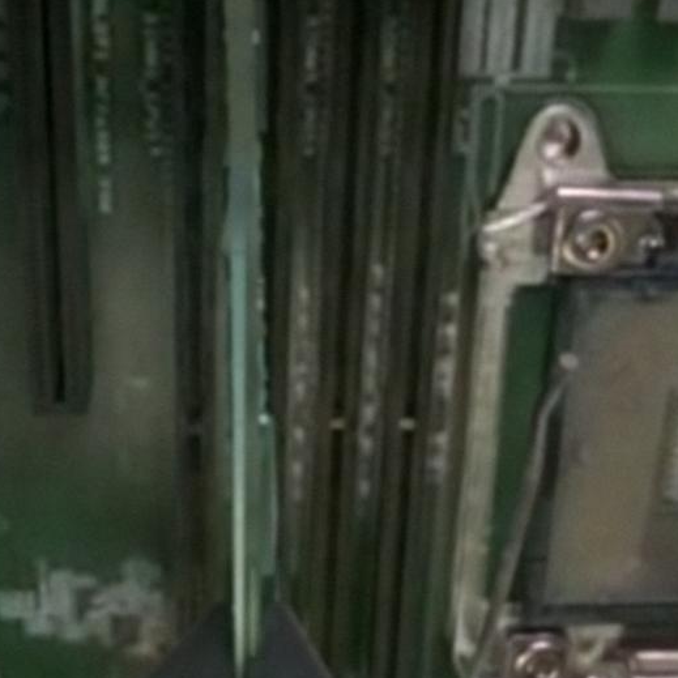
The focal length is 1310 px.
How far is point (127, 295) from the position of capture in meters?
0.180

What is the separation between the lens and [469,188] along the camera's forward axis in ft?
0.590

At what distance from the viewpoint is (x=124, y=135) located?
0.563ft

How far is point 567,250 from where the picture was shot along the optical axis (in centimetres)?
17.8

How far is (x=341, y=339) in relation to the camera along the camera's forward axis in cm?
18.4

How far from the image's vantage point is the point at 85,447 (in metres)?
0.188

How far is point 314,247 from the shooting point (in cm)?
18.1

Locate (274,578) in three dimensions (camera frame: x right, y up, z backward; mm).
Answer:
(-6, -21, -114)

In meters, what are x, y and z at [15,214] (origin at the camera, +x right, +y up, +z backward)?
(-0.043, 0.016, -0.174)

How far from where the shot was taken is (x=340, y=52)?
166mm

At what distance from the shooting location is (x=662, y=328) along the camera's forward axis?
0.189 m

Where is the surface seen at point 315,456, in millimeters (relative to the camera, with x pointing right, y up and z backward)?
(-3, -17, -188)
